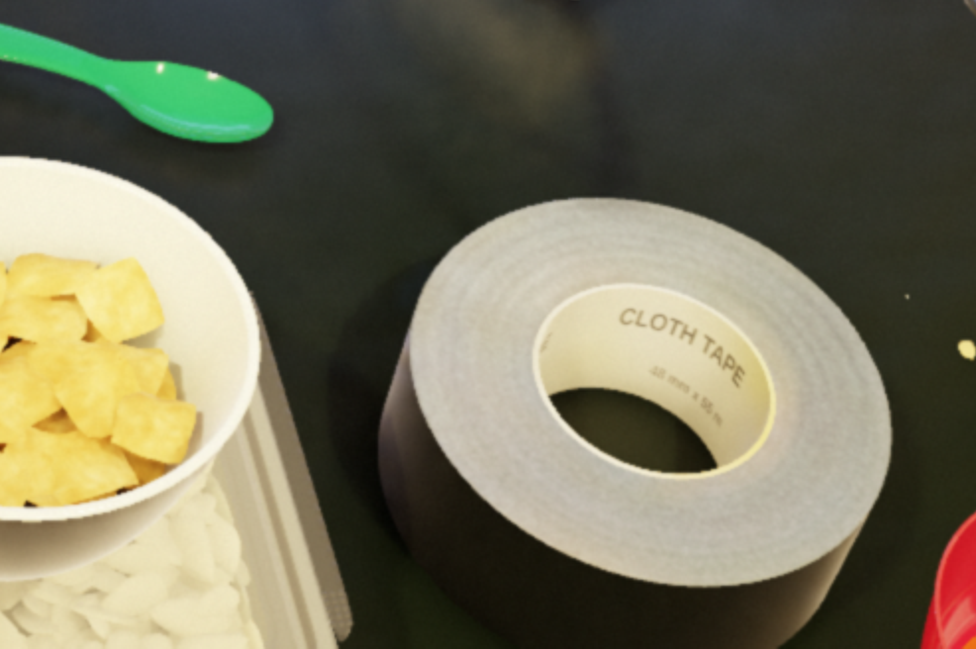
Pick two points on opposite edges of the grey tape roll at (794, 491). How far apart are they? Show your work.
Actual size: about 15.9 cm
Opposite edges: (380, 423), (890, 423)
Apparent size = 890 - 380 = 510 px
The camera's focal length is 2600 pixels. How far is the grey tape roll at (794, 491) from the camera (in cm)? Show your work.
Depth = focal length * actual size / apparent size = 2600 * 15.9 / 510 = 81.1 cm
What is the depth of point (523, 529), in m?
0.745
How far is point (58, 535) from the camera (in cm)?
61.2
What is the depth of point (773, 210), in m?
0.946
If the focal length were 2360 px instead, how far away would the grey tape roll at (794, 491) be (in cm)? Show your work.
Depth = focal length * actual size / apparent size = 2360 * 15.9 / 510 = 73.6 cm
